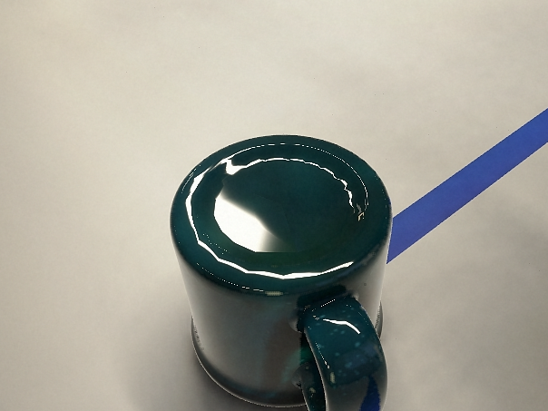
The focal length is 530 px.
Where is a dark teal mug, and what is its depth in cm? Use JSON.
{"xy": [262, 267], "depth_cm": 20.5}
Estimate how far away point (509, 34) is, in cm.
51.4
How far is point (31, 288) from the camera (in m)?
0.315
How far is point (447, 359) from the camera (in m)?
0.275
